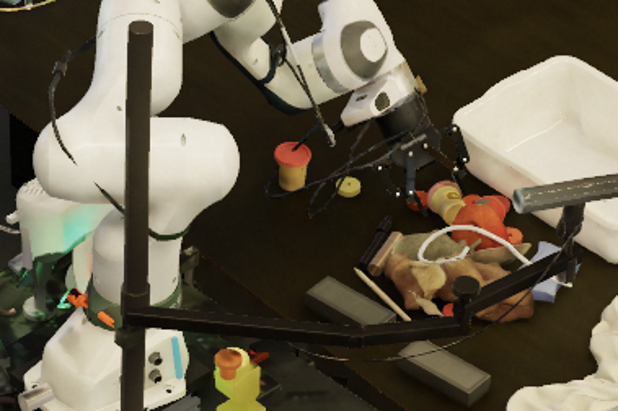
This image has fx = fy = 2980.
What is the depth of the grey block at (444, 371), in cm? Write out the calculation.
Physical size ≈ 5.7 cm
Endpoints: (435, 389), (454, 355)
Apparent size = sqrt((454 - 435)^2 + (389 - 355)^2) = 39 px
Depth = focal length * physical size / apparent size = 2980 * 5.7 / 39 = 435.5 cm
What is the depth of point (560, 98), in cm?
465.7
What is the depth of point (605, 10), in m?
4.92
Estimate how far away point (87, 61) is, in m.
4.73
